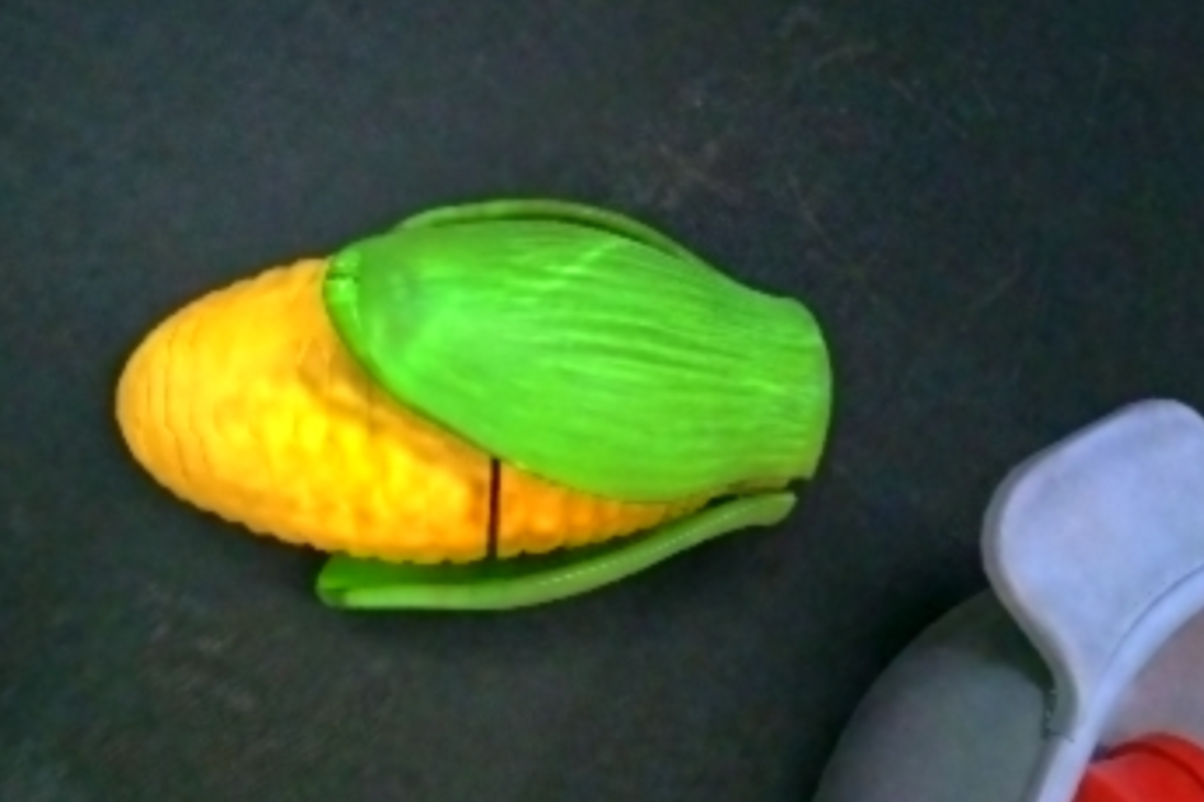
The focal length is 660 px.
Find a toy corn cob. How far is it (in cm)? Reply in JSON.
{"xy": [617, 351], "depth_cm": 6.6}
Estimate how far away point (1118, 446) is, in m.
0.07
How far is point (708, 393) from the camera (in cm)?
7.1
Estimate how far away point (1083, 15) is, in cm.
18.2
